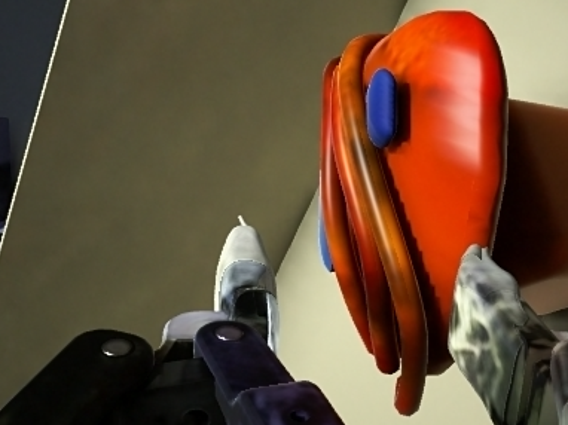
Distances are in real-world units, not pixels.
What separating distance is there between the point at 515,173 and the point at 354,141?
0.176 ft

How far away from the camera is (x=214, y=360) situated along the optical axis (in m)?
0.115

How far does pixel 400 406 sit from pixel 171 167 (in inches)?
7.18

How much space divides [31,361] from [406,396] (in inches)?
9.47

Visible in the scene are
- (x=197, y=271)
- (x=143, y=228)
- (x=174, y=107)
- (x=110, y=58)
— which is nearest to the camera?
(x=110, y=58)

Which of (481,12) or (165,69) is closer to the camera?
(165,69)

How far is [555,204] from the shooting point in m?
0.210

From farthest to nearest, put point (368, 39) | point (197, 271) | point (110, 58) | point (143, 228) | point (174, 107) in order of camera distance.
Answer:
point (197, 271), point (143, 228), point (174, 107), point (110, 58), point (368, 39)

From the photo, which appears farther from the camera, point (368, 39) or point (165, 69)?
point (165, 69)

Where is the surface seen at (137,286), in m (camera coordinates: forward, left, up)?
(0.384, 0.077, -0.039)

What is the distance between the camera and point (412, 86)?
0.176 meters

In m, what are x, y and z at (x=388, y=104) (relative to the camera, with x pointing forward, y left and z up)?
(0.172, -0.024, 0.025)

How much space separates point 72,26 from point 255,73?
0.094 m

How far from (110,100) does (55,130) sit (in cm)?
2.6

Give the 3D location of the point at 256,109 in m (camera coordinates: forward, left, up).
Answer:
(0.356, 0.014, 0.050)

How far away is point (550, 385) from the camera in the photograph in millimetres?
130

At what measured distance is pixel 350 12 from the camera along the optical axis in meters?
0.352

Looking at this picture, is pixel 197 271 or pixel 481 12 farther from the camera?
pixel 197 271

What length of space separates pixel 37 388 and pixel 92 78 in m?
0.214

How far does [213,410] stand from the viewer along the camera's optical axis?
0.114 m

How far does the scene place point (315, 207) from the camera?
417mm

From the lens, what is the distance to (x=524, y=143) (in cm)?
21.3

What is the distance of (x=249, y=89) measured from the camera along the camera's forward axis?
34.7 cm
